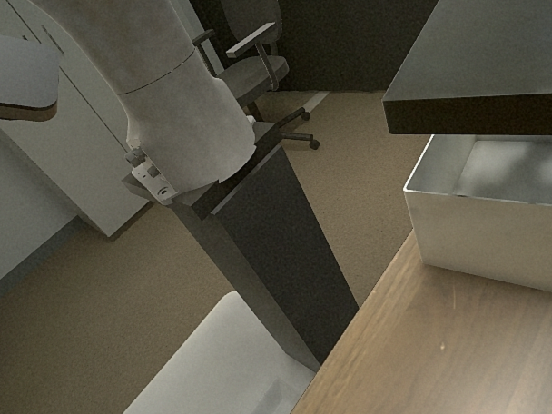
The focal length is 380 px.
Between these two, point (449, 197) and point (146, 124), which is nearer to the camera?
point (449, 197)

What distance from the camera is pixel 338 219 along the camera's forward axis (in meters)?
1.665

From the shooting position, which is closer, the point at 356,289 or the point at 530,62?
the point at 530,62

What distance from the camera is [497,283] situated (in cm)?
26.5

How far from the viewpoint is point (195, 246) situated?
194.7cm

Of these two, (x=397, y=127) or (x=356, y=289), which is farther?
(x=356, y=289)

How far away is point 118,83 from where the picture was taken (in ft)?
1.361

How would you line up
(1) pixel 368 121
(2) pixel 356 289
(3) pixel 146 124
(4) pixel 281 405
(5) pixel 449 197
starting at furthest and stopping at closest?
(1) pixel 368 121 → (2) pixel 356 289 → (4) pixel 281 405 → (3) pixel 146 124 → (5) pixel 449 197

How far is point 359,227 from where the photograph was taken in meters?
1.577

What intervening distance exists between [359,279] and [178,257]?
0.975 meters

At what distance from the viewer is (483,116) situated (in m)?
0.176

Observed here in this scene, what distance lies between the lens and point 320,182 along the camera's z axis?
6.279 ft

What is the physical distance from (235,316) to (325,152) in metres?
1.282

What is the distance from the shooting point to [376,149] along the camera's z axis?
6.299 feet

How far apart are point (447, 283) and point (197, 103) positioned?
0.323m

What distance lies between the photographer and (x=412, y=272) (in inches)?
11.77

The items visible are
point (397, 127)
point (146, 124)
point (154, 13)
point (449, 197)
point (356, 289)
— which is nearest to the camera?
point (397, 127)

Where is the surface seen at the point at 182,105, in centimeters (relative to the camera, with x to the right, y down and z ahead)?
(-10.6, -11.5, 43.2)

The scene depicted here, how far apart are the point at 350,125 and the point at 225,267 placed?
172.5 centimetres

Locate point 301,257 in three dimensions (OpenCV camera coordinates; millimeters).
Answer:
(42, 81, 612)

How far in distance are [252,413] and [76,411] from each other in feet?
3.473

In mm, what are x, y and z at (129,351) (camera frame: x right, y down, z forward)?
(-616, 608, 1601)

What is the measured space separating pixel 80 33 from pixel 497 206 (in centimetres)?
39.8
